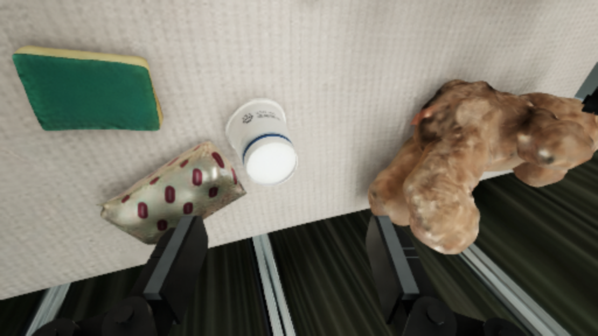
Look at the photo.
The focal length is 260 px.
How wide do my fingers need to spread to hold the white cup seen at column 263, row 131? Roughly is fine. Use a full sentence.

From the image, the width of the white cup seen at column 263, row 131 is estimated at 6 centimetres.

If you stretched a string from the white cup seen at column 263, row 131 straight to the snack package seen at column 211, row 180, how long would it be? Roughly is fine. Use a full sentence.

The actual distance between the white cup seen at column 263, row 131 and the snack package seen at column 211, row 180 is close to 9 centimetres.

